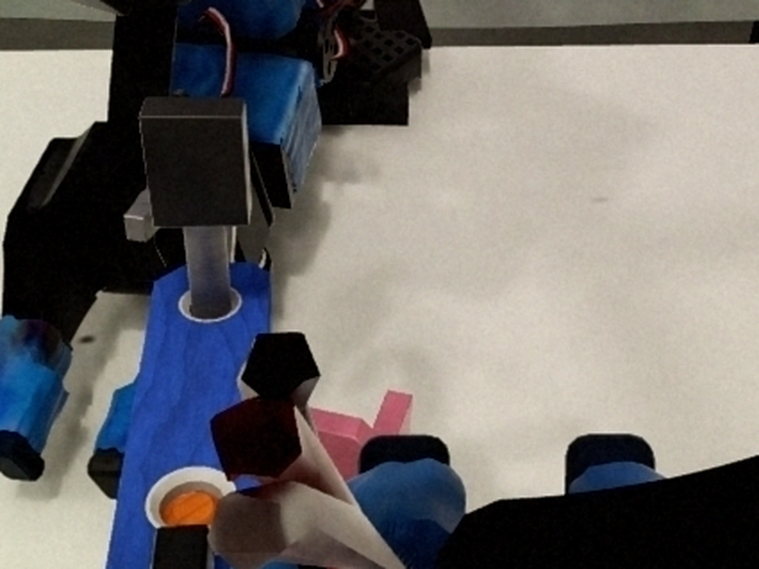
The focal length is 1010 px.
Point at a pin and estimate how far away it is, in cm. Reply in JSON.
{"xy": [190, 132], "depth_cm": 18.2}
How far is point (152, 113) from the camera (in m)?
0.18
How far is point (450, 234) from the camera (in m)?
0.38
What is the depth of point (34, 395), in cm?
25.8
